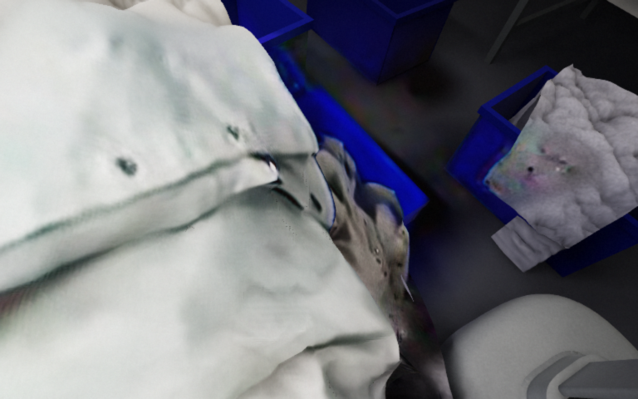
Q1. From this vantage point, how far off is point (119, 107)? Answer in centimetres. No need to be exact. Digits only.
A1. 24

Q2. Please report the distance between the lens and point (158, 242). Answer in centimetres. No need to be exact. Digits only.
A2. 23

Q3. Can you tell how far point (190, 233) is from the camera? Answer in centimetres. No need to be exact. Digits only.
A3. 24

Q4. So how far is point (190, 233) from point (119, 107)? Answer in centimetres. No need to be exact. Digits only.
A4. 10

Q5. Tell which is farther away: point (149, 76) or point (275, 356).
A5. point (149, 76)

